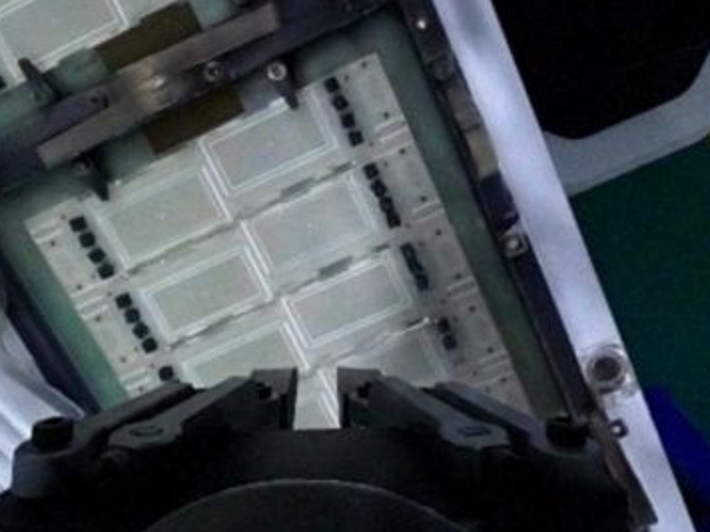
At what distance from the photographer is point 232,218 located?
242 mm

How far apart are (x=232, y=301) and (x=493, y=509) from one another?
0.654 ft

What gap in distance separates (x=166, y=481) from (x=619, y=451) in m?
0.26

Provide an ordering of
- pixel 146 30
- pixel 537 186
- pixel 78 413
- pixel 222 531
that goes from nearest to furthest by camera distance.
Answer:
pixel 222 531 < pixel 146 30 < pixel 537 186 < pixel 78 413

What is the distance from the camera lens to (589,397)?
0.913 ft

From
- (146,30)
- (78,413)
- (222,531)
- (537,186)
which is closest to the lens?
(222,531)

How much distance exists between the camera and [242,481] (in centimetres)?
8.3

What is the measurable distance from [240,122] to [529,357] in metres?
0.19

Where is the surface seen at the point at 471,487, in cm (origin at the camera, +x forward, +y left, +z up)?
(8.2, -1.7, -3.1)

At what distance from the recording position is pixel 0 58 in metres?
0.21

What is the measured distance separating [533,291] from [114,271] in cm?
20.4

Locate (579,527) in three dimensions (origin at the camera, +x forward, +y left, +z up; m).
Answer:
(0.073, -0.028, -0.032)

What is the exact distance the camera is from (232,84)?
22.1 cm

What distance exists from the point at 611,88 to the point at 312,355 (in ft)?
1.99

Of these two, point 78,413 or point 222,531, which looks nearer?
point 222,531

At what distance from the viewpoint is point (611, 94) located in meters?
0.67

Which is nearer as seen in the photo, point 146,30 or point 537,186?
point 146,30

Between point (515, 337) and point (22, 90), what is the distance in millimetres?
268

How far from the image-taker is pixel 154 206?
9.33 inches

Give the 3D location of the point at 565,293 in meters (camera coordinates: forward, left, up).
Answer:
(0.263, -0.102, -0.011)

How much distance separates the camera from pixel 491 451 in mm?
81

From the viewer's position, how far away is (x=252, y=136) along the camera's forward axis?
228 mm
